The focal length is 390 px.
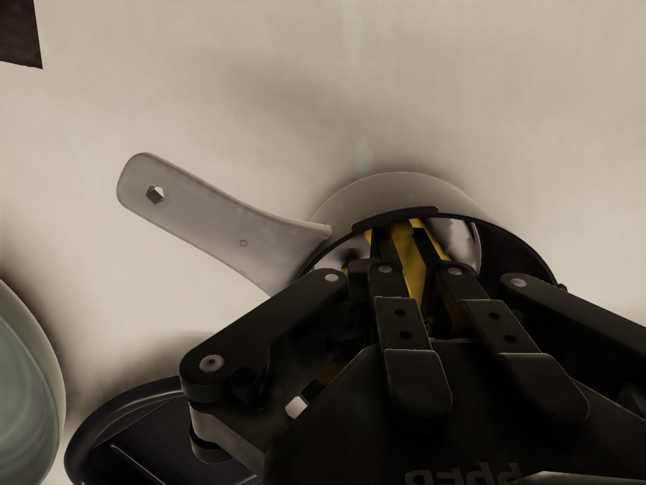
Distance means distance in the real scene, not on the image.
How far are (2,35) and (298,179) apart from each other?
15.6 centimetres

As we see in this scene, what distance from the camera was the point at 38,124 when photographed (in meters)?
0.203

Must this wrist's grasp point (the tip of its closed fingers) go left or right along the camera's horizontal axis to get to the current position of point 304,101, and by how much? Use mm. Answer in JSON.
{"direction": "left", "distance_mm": 42}

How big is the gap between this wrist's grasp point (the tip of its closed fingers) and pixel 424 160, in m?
0.062

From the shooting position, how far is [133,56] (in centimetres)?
19.0

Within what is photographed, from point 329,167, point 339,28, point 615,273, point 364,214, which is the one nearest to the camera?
point 364,214

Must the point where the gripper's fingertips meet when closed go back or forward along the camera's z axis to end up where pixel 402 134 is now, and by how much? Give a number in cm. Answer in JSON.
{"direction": "forward", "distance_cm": 3.0}

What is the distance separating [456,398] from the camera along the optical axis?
0.082 meters

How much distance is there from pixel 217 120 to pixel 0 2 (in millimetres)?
109

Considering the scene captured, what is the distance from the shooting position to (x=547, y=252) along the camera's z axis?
22.8 centimetres

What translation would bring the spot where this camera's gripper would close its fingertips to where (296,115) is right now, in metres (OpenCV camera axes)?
(-0.046, -0.067, 0.027)

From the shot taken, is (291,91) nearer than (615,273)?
Yes

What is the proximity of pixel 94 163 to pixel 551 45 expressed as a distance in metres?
0.239

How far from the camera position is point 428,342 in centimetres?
8.9

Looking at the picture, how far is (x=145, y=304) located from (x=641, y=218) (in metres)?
0.297

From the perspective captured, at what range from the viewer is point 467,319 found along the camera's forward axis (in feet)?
0.335

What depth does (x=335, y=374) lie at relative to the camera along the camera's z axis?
201 millimetres

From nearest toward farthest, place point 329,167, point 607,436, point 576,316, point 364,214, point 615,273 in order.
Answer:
point 607,436, point 576,316, point 364,214, point 329,167, point 615,273

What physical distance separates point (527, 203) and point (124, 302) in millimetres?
248

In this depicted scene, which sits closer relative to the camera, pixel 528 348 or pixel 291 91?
pixel 528 348

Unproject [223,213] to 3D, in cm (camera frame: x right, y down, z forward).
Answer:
(-3.6, -1.1, 14.3)

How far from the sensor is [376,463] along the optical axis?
6.8cm

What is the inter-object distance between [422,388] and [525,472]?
21mm

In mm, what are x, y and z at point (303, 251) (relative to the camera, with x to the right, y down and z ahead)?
(-7, 3, 149)

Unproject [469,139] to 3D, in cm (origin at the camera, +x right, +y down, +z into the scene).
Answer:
(7.6, -5.4, 20.3)

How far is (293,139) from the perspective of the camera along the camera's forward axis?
20.4 centimetres

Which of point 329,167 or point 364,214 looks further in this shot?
point 329,167
